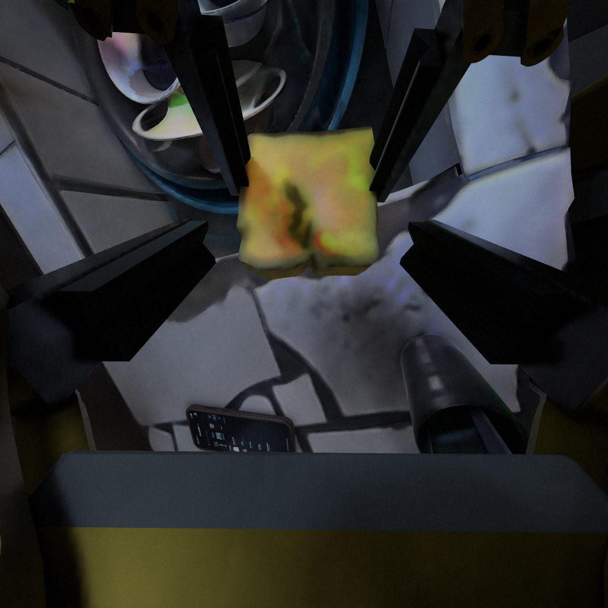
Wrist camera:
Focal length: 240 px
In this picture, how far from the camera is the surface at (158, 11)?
Maybe 6.7 cm.

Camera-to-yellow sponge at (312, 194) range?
Somewhere near 14.1 cm.

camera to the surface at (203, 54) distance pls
8.1 cm.

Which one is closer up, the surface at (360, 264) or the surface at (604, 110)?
It looks like the surface at (360, 264) is nearer.

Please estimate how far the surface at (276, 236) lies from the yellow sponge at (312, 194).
3.4 cm or so.

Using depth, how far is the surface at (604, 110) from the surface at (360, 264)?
66.8 cm

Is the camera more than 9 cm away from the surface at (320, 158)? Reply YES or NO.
YES.

